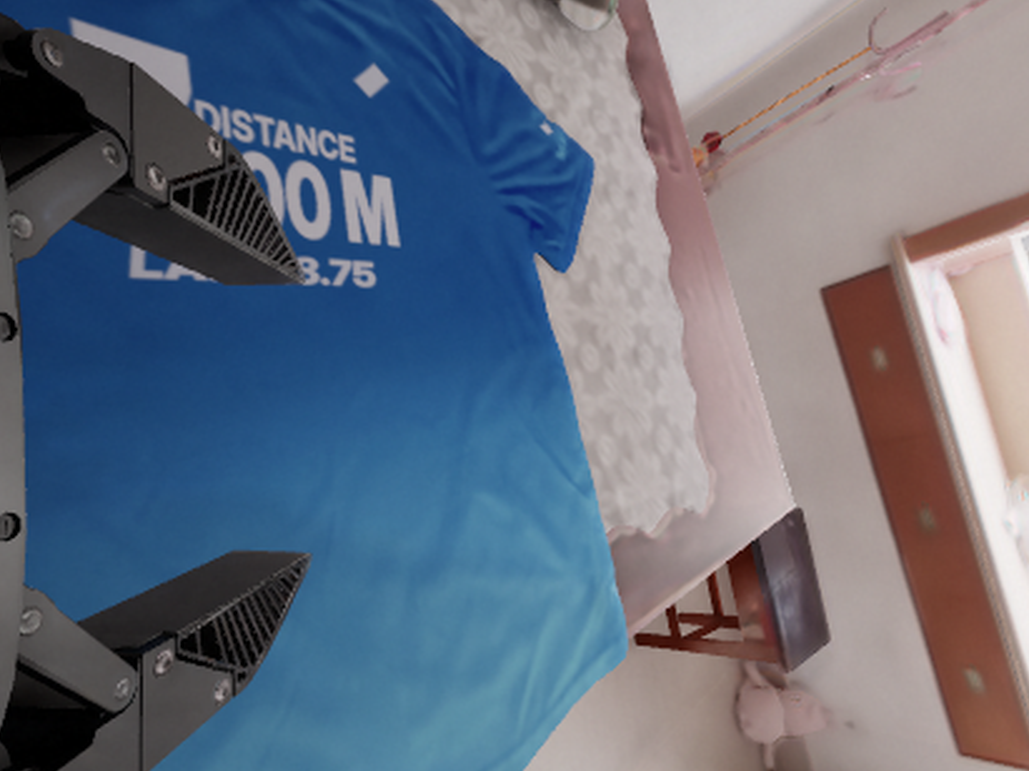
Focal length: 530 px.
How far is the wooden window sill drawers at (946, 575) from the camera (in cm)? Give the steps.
Real size: about 147.0 cm
Opposite edges: (856, 277), (1004, 765)
Size in the image = sqrt((1004 - 856)^2 + (765 - 277)^2) = 510 px
Distance from the camera = focal length * real size / size in the image = 530 * 147.0 / 510 = 152.8 cm
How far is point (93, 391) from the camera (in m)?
0.283
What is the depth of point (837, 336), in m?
1.622
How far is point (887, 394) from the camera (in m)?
1.558
